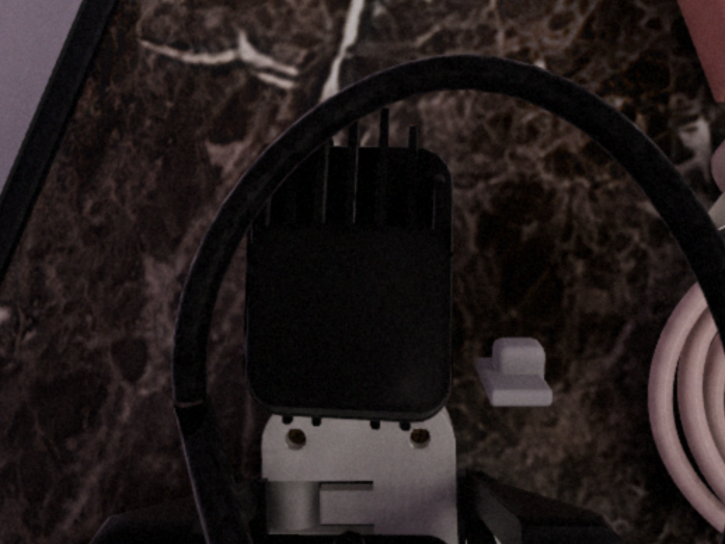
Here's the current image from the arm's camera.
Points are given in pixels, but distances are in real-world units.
Please give distance of the spot at (124, 58) from the spot at (175, 425).
148 millimeters.
Checking: how far is the spot at (602, 268) from the spot at (470, 31)?
95 millimeters.
Say the depth of the spot at (470, 31).
227 millimeters.
What distance is the spot at (602, 268) from the camera at?
209 millimeters.
Of the spot at (124, 145) and the spot at (645, 46), which is a longer way from the camera?
The spot at (124, 145).
